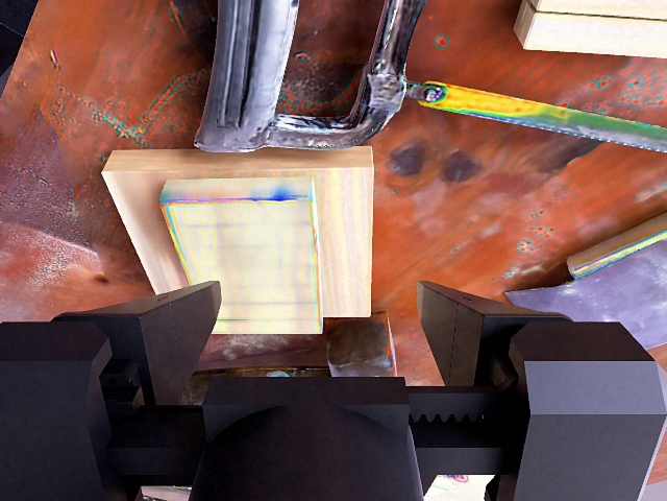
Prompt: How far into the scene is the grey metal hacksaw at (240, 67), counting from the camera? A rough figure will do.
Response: It's about 21 centimetres away.

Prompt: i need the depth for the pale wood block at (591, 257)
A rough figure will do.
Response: Close to 32 centimetres.

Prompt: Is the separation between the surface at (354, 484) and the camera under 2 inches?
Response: No.

